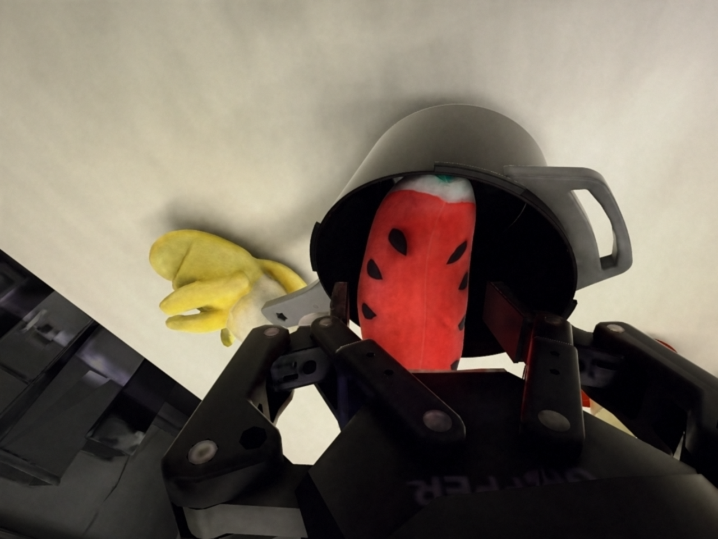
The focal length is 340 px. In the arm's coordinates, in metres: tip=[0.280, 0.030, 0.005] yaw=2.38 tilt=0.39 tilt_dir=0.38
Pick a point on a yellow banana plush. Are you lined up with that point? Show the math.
Yellow banana plush: pixel (212, 280)
Spot straight below the gripper: (415, 266)
Offset right in the picture: about -0.136 m
Offset up in the picture: about -0.037 m
Picture right, in the arm's axes = (cos(yaw), sin(yaw)) = (cos(2.38), sin(2.38)) = (-0.724, 0.690)
Picture up, in the arm's axes = (-sin(yaw), cos(yaw)) = (-0.690, -0.724)
Move = offset right * picture right + offset up * picture up = -0.136 * (-0.724, 0.690) + (-0.037) * (-0.690, -0.724) = (0.124, -0.067) m
Goal = tip + move = (0.280, 0.030) + (0.124, -0.067) = (0.404, -0.037) m
Length of the move = sqrt(0.124^2 + (-0.067)^2) = 0.141 m
Lined up (within 0.02 m)? 0.141 >= 0.02, so no
